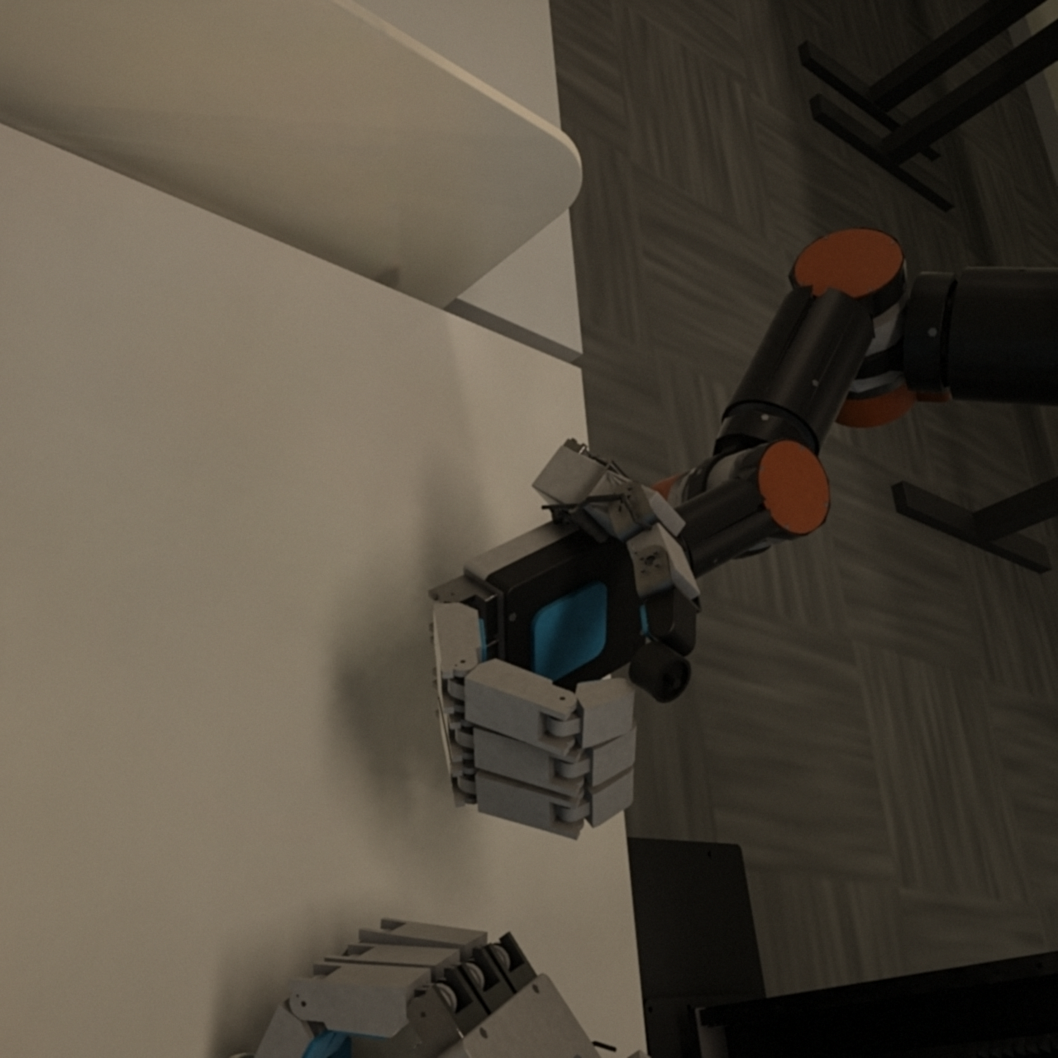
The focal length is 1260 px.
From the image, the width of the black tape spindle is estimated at 3.1 centimeters.
